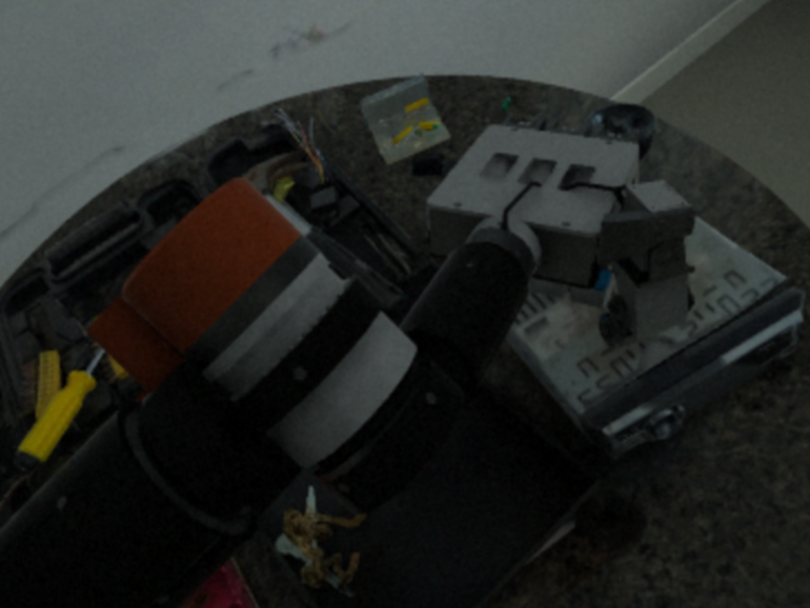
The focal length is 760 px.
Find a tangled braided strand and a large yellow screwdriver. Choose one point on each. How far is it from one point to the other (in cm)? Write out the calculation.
Tangled braided strand: at (302, 531), depth ≈ 63.1 cm
Large yellow screwdriver: at (76, 387), depth ≈ 73.8 cm
Difference across the image ≈ 25.2 cm
Depth difference = 73.8 − 63.1 = 10.7 cm
Straight-line distance = √(difference across the image² + depth difference²) = √(25.2² + 10.7²) = 27.4 cm
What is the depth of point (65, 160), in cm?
108.2
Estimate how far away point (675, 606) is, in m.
0.529
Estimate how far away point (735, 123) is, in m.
1.682
